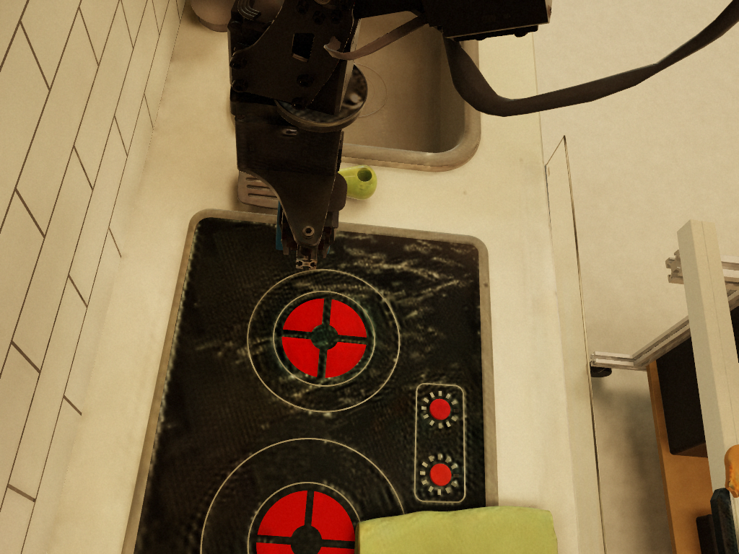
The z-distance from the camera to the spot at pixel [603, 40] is 1543 mm.
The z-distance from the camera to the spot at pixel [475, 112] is 490 mm.
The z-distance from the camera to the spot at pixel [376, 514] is 358 mm.
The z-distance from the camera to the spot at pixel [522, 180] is 475 mm.
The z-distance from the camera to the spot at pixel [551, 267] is 446 mm.
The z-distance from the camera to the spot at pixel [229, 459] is 361 mm.
